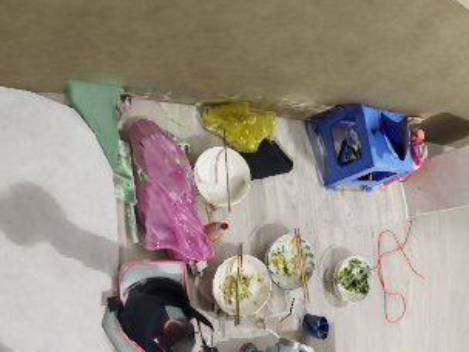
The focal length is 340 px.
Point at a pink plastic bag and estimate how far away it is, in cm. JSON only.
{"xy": [162, 187], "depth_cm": 93.2}
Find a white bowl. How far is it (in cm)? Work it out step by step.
Pixel: (263, 286)
Opposite edges: (254, 313), (257, 258)
Size in pixels = sqrt((257 - 254)^2 + (313 - 258)^2) = 55 px
True size: about 17.9 cm
Distance from the camera = focal length * true size / size in pixels = 340 * 17.9 / 55 = 110.7 cm
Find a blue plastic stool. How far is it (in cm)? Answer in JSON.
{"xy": [377, 156], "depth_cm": 112.6}
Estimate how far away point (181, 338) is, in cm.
87.3
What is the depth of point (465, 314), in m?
1.58
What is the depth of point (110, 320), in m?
0.87
